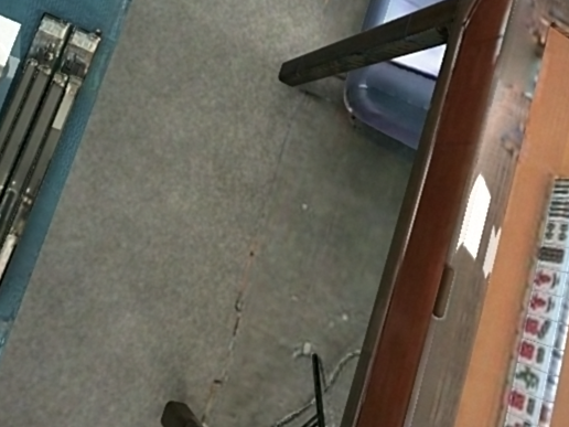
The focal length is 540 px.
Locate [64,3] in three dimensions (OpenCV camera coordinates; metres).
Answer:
(-0.215, -0.204, 0.496)

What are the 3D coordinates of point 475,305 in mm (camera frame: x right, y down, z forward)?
(245, 113, 744)

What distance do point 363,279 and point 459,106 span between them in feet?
2.908

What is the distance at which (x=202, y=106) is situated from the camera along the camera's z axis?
1.354 meters

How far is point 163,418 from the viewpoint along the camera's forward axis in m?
1.357

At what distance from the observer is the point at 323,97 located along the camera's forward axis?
1516mm

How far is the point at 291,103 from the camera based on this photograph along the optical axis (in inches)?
57.91

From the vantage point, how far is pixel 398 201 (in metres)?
1.659

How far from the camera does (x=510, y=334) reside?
2.601ft

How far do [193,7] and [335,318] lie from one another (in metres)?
0.928

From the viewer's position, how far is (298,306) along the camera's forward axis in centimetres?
152.5

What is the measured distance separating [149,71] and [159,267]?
48.0 cm

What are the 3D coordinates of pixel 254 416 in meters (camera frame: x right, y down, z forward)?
(-0.083, 0.511, 1.488)

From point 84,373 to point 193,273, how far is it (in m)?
0.330

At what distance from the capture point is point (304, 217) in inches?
59.67

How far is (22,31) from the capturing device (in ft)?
1.582
